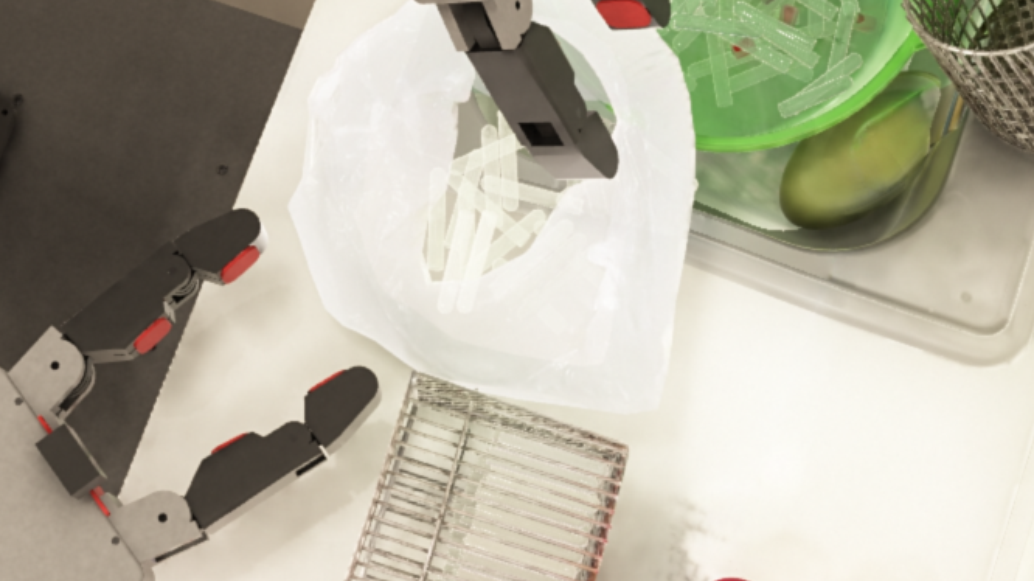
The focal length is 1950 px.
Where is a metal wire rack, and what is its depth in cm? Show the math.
Pixel: (460, 404)
Endpoints: (374, 491), (600, 564)
Span in the image = √((600 - 374)² + (564 - 491)²) = 237 px
True span ≈ 14.8 cm
Distance = focal length · true span / span in the image = 1950 · 14.8 / 237 = 121.8 cm
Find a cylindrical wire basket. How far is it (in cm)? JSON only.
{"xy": [940, 53], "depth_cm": 129.4}
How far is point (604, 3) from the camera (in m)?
1.300
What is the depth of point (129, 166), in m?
1.925
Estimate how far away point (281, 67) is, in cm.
195.0
